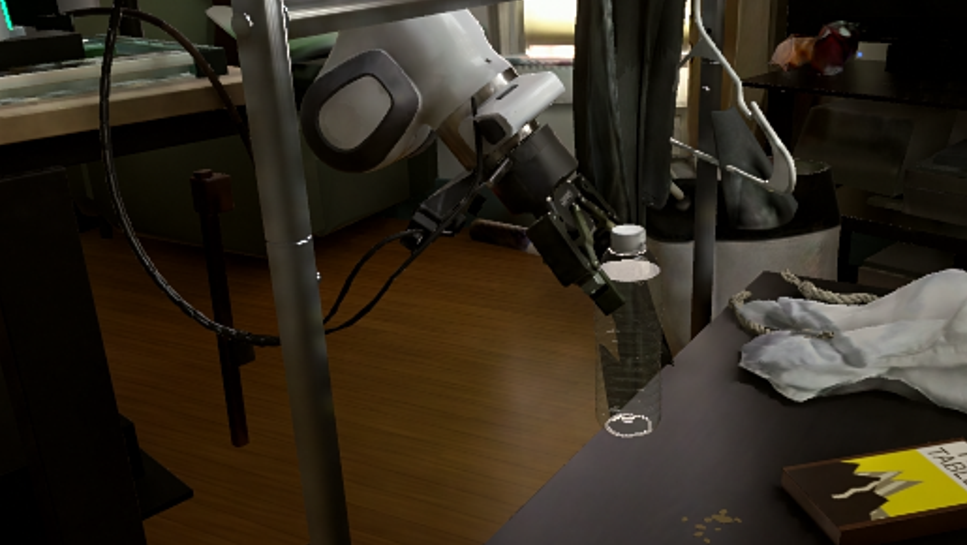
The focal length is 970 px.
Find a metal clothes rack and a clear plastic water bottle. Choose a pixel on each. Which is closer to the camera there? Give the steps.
Metal clothes rack: pixel (299, 320), depth: about 54.0 cm
Clear plastic water bottle: pixel (631, 322), depth: about 85.1 cm
Depths: 54.0 < 85.1
Answer: metal clothes rack
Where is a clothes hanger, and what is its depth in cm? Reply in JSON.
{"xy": [782, 168], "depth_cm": 92.4}
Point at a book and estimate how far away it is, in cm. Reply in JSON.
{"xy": [860, 500], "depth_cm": 75.7}
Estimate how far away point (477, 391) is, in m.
2.01
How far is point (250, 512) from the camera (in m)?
1.62
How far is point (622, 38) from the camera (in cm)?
96.5
